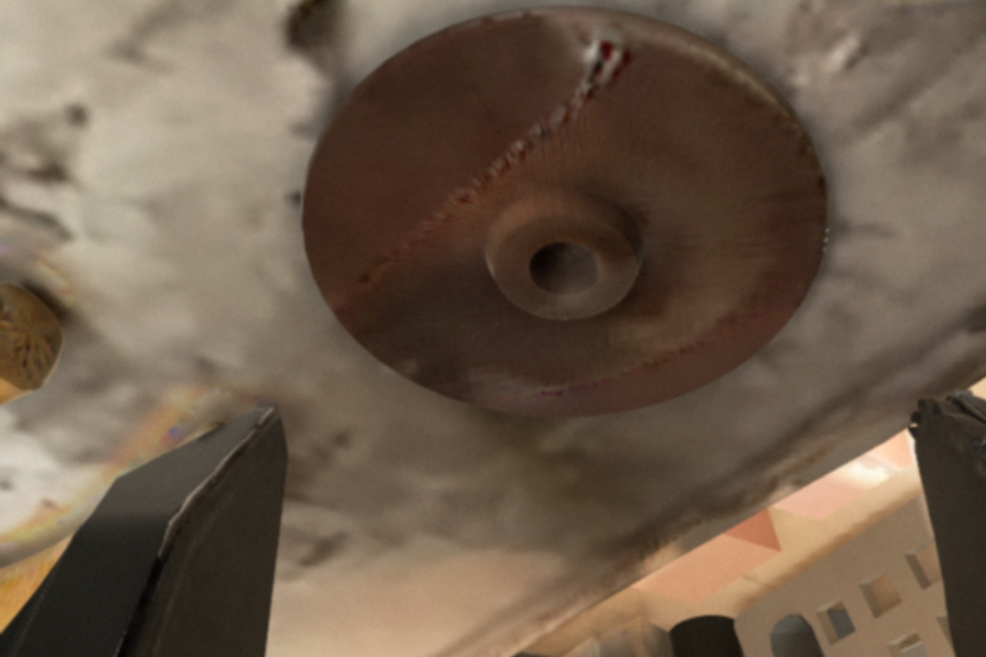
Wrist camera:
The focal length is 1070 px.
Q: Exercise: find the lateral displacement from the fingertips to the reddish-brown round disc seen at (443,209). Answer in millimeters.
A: Left by 17 mm.
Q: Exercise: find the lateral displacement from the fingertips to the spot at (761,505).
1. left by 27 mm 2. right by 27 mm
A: 2. right by 27 mm
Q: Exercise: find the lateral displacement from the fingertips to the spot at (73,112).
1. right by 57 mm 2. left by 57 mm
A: 2. left by 57 mm
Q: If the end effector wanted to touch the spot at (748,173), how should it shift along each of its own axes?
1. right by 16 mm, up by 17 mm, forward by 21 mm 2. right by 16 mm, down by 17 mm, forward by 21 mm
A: 1. right by 16 mm, up by 17 mm, forward by 21 mm
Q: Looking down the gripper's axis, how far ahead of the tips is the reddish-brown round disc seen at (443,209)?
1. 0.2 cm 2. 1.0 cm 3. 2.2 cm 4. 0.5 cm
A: 3. 2.2 cm
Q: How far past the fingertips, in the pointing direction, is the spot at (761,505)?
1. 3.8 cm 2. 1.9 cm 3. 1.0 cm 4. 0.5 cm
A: 1. 3.8 cm
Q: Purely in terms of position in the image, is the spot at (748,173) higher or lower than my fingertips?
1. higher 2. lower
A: 1. higher
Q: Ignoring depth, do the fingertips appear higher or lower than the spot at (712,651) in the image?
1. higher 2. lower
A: 1. higher
